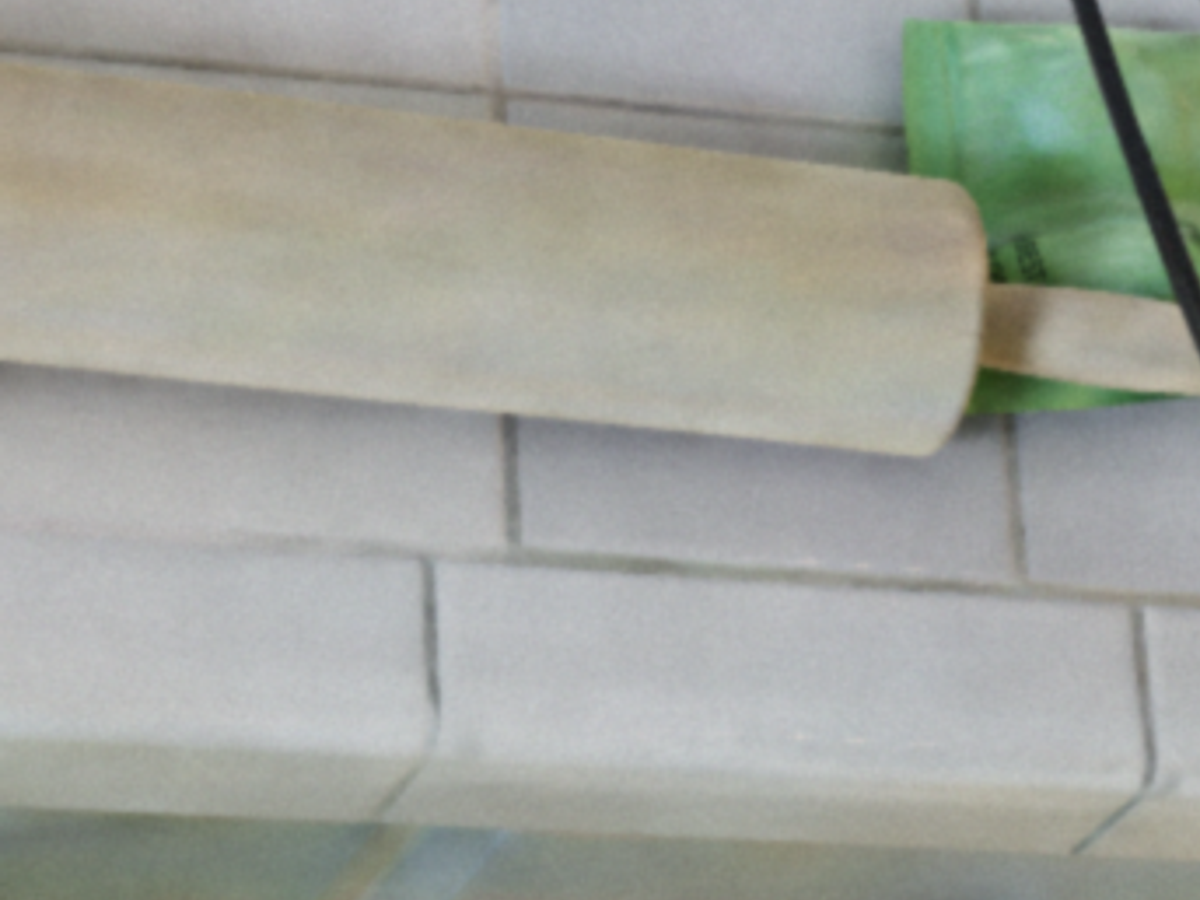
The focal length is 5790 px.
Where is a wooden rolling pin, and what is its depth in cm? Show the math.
Location: (841, 355)
Edge pixels: (588, 420), (618, 140)
Size in the image = sqrt((618 - 588)^2 + (420 - 140)^2) = 282 px
Physical size ≈ 5.7 cm
Distance from the camera = focal length * physical size / size in the image = 5790 * 5.7 / 282 = 117.0 cm
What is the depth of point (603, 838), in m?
1.250
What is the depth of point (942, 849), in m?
1.275
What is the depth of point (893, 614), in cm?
121.1
